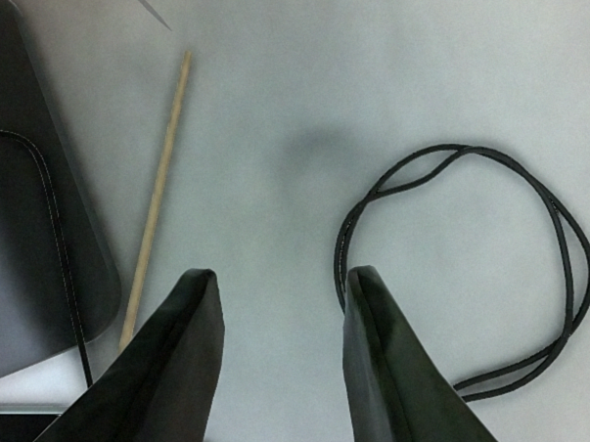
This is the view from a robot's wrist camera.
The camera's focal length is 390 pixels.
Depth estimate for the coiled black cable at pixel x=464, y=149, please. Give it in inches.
8.3in
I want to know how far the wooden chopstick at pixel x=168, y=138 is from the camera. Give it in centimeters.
22.9cm
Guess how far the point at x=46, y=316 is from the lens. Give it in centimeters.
22.2cm
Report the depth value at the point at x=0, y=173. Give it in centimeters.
22.9cm
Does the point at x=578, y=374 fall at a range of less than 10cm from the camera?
Nope
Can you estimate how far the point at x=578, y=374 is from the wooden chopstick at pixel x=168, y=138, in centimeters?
26.3cm
